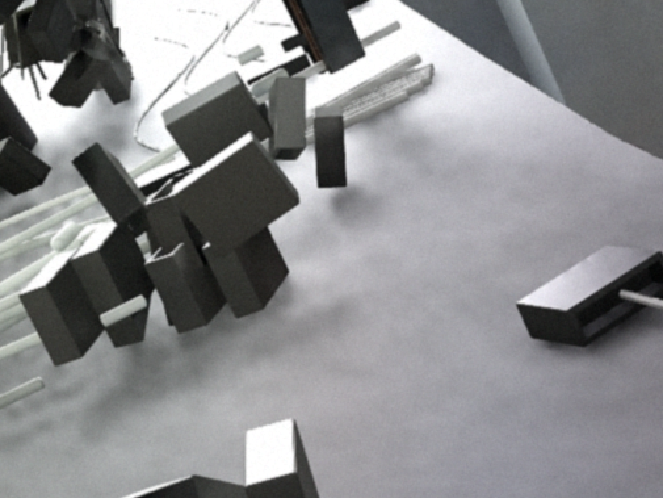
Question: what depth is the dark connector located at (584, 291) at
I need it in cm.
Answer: about 51.3 centimeters

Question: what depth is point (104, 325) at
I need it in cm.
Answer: about 64.9 centimeters

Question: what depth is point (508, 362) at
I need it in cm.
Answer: about 52.3 centimeters

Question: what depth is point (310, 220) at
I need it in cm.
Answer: about 73.6 centimeters

